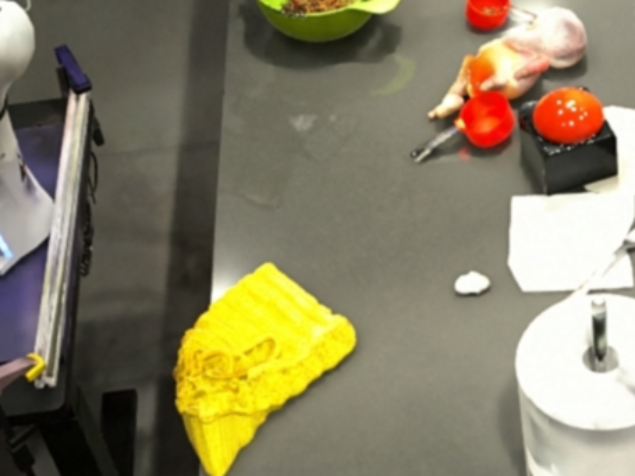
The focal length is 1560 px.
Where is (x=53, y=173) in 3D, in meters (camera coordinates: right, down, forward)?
(-0.379, -0.094, 2.282)

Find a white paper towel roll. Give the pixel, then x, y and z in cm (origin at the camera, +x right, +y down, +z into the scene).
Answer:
[598,434], at (27.1, 19.1, 150.0)

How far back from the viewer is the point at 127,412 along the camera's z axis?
2921 millimetres

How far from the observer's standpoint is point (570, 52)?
2116mm

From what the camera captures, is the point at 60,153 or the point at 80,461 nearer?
the point at 60,153

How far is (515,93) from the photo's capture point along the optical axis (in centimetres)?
211.2

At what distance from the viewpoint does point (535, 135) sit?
1972 millimetres

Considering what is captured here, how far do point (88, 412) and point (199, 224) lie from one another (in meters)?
0.848

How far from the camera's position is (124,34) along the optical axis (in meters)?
3.818

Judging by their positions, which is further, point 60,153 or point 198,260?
point 198,260

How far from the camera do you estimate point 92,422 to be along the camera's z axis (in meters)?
2.587

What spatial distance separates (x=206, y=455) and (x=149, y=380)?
1309mm

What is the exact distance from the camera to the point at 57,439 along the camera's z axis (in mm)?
2526

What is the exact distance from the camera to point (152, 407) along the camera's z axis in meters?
3.043

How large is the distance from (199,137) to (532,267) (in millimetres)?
1711

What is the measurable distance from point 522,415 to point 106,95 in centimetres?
225.9

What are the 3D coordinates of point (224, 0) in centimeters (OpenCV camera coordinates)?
(-22.9, -58.7, 384.8)

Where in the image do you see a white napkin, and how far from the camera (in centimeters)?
(556,244), 194.5 centimeters

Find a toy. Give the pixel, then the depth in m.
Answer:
(557, 39), 2.111 m

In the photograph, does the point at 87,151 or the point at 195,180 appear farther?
the point at 195,180

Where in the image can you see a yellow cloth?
(216,390)
